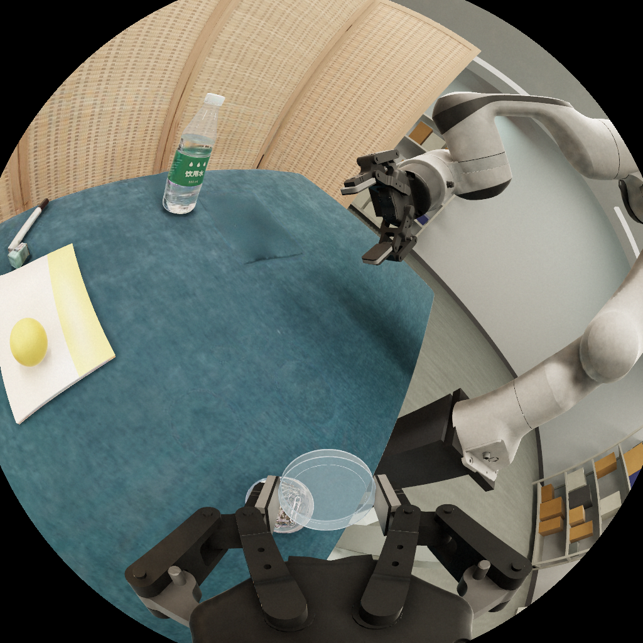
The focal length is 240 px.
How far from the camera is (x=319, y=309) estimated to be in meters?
0.415

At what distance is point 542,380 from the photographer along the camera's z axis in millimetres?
282

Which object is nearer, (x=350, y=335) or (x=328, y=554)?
(x=328, y=554)

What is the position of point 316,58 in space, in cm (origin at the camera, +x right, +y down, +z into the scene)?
(-2.0, -109.8, 57.9)

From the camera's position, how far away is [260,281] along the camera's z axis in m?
0.380

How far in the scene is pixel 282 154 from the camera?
93.8 centimetres

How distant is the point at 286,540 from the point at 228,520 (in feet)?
0.547

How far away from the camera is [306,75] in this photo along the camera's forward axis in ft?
2.136

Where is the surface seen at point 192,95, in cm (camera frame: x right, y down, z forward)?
(-43.3, -75.8, 47.6)

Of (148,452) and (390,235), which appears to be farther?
(390,235)

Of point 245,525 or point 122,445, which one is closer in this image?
point 245,525

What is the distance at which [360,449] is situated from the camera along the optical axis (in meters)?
0.293

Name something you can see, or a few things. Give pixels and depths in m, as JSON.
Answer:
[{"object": "clear water bottle", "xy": [193, 137], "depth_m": 0.260}, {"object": "clear round lid", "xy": [318, 475], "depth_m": 0.119}]

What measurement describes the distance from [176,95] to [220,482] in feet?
3.256

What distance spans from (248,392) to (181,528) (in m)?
0.205

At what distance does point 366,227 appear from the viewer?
81.5 cm

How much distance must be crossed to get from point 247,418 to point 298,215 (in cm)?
52.2

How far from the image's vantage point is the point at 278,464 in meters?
0.230
